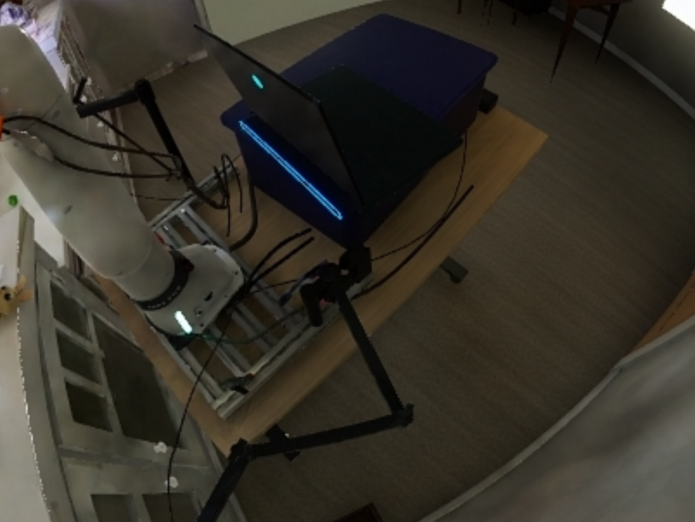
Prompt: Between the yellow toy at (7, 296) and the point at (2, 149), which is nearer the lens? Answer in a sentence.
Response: In the comparison between the point at (2, 149) and the yellow toy at (7, 296), the closer to the camera is the point at (2, 149).

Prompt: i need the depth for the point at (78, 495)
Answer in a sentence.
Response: The point at (78, 495) appears at a camera distance of 50.8 cm.

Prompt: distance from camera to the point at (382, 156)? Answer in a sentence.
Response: In this image, the depth of the point at (382, 156) is roughly 68.9 cm.

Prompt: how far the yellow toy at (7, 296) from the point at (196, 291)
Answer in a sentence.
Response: The actual distance between the yellow toy at (7, 296) and the point at (196, 291) is close to 38.7 cm.

